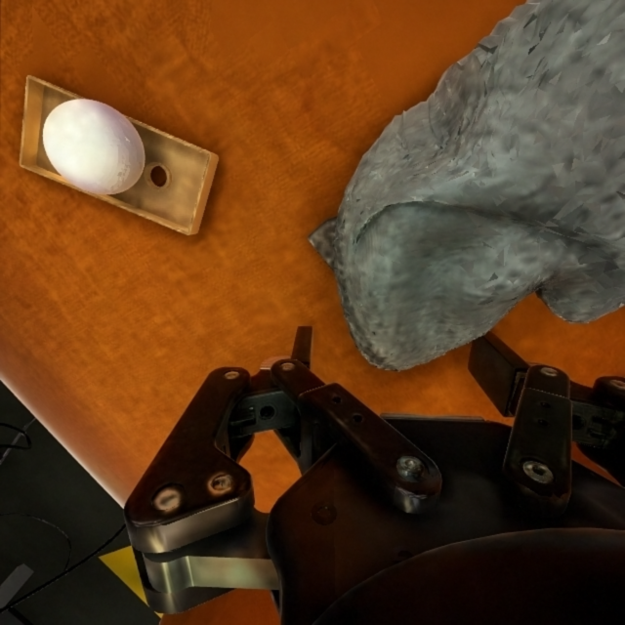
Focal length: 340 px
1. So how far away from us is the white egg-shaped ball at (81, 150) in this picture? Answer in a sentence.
That's 12.9 centimeters.
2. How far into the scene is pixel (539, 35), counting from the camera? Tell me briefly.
Estimated at 8.0 centimeters.
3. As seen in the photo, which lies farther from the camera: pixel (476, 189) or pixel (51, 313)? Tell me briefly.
Probably pixel (51, 313).
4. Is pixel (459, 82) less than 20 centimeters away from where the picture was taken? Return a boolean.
True
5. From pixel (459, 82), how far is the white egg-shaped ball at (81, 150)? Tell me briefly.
Close to 13.4 centimeters.
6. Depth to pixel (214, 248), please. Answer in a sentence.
The camera is 17.4 centimeters from pixel (214, 248).
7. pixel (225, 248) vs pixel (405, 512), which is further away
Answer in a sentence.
Pixel (225, 248) is further away.
